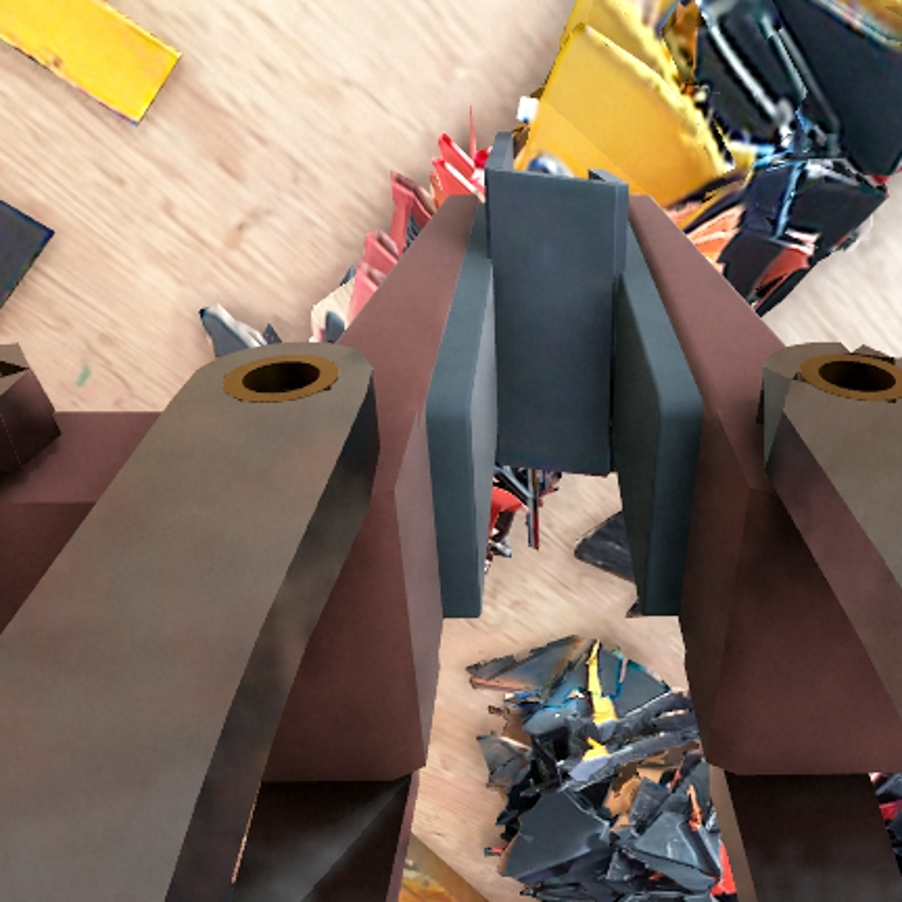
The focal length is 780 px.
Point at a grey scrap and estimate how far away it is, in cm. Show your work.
Position in the image: (560, 253)
Opposite edges: (556, 175), (556, 471)
Span in pixels = 471 - 175 = 296 px
Actual span ~ 3.2 cm
Depth = focal length * actual span / span in pixels = 780 * 3.2 / 296 = 8.4 cm
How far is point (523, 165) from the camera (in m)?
0.17
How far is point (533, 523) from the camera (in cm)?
20.7
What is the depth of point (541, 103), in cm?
16.6
